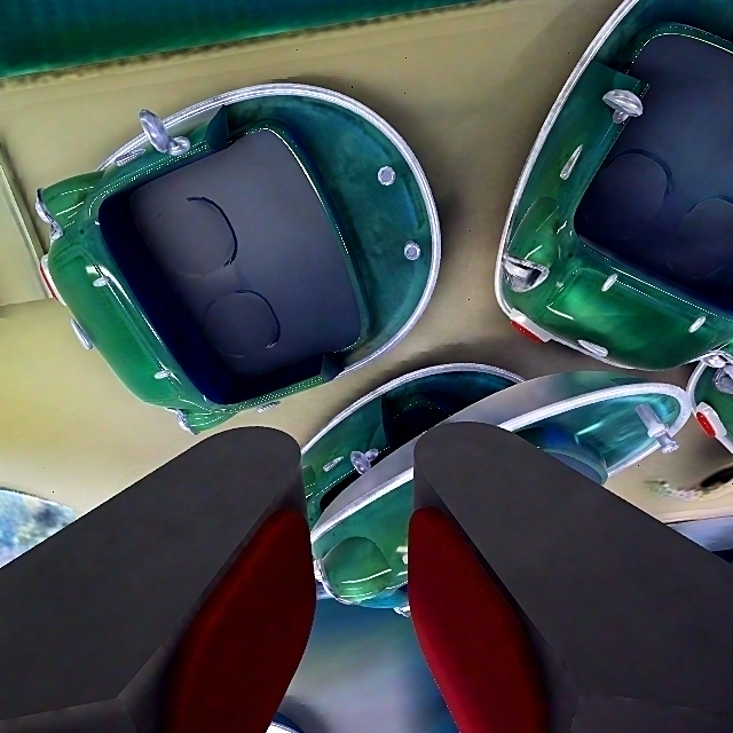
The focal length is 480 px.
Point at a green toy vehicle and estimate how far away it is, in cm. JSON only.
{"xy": [276, 247], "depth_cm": 22.3}
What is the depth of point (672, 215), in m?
0.219
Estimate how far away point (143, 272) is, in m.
0.216
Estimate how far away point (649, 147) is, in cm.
20.5
